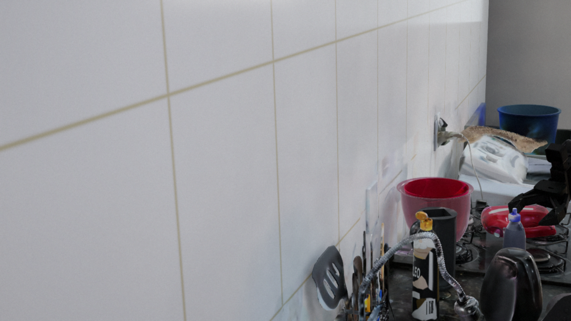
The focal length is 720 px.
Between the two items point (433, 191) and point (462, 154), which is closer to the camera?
point (433, 191)

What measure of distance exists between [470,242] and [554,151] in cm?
41.0

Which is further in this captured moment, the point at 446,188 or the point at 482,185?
the point at 482,185

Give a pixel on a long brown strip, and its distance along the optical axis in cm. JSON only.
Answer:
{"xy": [479, 131], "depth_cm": 319.6}

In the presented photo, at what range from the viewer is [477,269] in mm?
1993

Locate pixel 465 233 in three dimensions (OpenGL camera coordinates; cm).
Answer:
(53.8, -21.9, -216.0)

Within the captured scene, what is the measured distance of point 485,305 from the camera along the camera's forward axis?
163.6 cm

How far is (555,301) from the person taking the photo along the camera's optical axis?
1248 mm

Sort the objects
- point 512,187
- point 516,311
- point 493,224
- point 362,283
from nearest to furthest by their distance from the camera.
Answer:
1. point 362,283
2. point 516,311
3. point 493,224
4. point 512,187

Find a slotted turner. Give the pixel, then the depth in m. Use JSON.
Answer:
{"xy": [324, 259], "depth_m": 1.485}

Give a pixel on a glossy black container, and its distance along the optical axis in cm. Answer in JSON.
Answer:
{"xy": [515, 291], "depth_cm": 158.5}

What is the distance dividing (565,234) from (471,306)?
94.7cm

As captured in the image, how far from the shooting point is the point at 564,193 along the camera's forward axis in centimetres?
190.5

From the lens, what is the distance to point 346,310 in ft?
5.135

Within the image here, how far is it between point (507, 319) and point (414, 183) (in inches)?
24.62

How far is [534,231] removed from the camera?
2062 mm

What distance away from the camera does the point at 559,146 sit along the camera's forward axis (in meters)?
1.896

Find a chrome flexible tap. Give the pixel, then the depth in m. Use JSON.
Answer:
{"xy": [466, 313], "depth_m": 1.424}

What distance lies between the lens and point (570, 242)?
2192 mm

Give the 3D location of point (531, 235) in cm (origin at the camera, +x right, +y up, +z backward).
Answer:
(70.3, -21.4, -206.0)

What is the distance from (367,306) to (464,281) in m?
0.503
